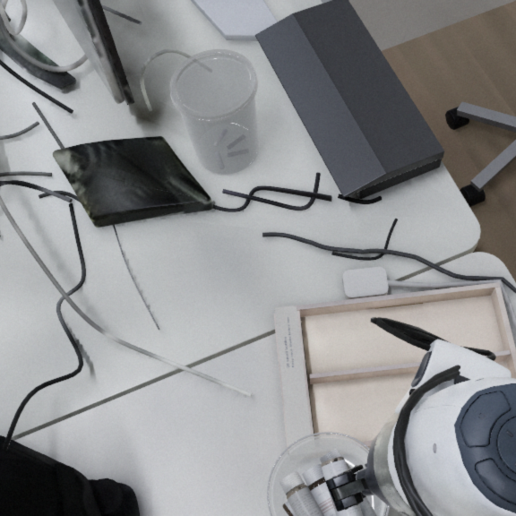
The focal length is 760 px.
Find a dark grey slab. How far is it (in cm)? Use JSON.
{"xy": [315, 75], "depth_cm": 105.4}
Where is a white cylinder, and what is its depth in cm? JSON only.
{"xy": [305, 507], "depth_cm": 72.2}
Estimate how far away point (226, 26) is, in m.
1.146
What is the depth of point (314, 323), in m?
0.944
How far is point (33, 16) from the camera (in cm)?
118.7
